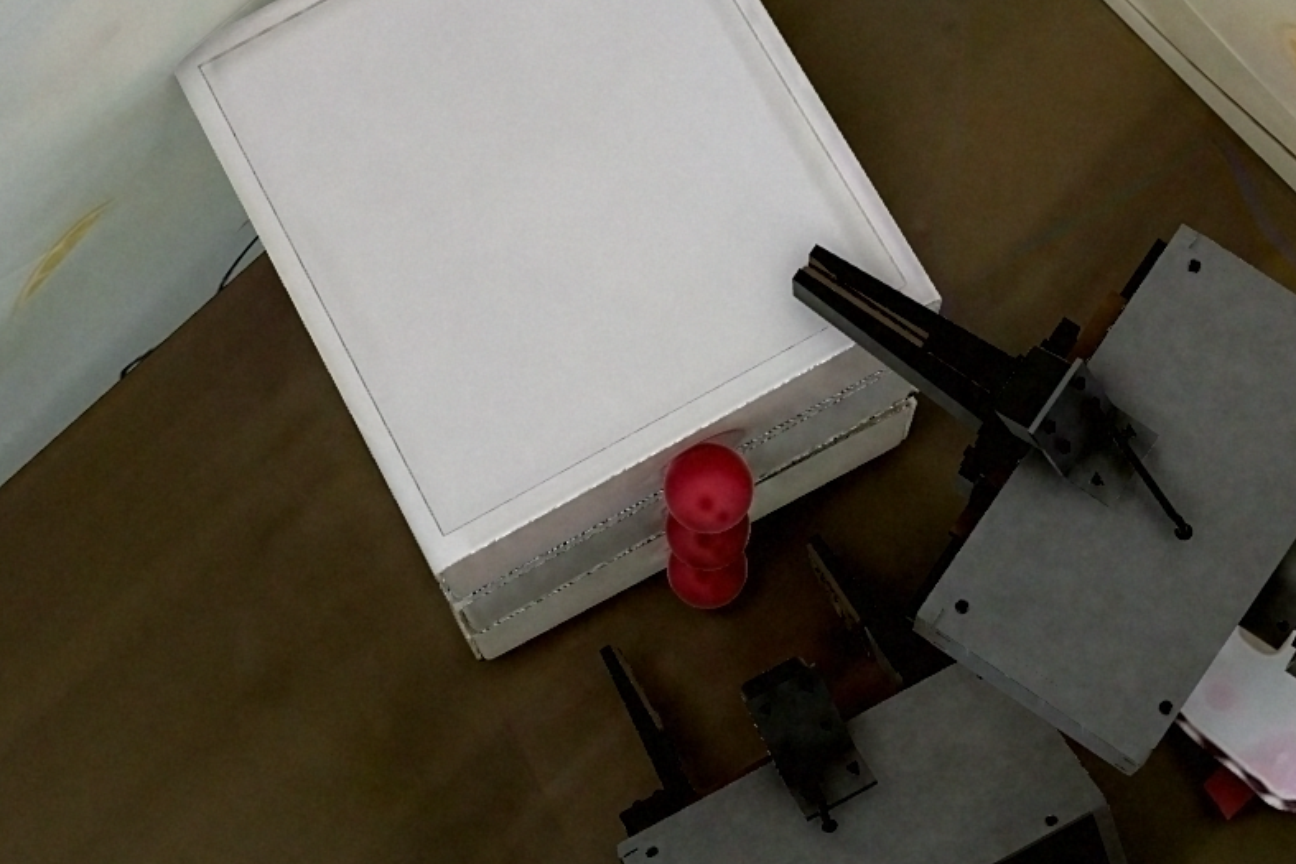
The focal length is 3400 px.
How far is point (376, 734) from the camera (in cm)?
129.7
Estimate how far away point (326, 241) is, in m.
1.096
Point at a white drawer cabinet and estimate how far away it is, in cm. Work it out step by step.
Pixel: (506, 325)
Edge pixels: (338, 388), (834, 125)
Size in pixels = √((834 - 338)² + (388 - 125)²) = 561 px
Real size ≈ 18.1 cm
Distance from the camera = focal length × real size / size in pixels = 3400 × 18.1 / 561 = 109.7 cm
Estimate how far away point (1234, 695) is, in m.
1.280
